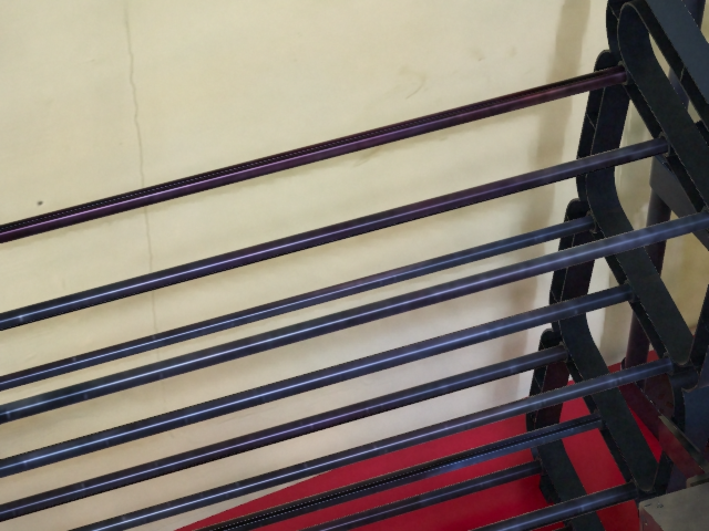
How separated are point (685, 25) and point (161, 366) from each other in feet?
1.295

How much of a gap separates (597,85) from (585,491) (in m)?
0.461

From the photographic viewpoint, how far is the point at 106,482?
1.808 metres

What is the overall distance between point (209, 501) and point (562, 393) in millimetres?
248

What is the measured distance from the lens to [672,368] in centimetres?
169.9

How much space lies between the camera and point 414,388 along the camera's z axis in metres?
1.867

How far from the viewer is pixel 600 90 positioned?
1722 mm

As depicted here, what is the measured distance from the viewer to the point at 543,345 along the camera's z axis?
194.3 cm

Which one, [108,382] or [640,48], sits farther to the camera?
[640,48]

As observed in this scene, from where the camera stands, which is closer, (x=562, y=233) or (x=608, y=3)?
(x=608, y=3)

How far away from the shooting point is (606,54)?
5.542ft

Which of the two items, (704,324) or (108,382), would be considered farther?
(704,324)

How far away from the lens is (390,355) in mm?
1694

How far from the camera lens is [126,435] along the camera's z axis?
164.9 centimetres

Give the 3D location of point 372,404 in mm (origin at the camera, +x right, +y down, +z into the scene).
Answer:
(13, 103, 1858)

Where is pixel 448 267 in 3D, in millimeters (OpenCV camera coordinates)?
(65, 1, 1749)

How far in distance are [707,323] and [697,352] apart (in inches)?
1.58
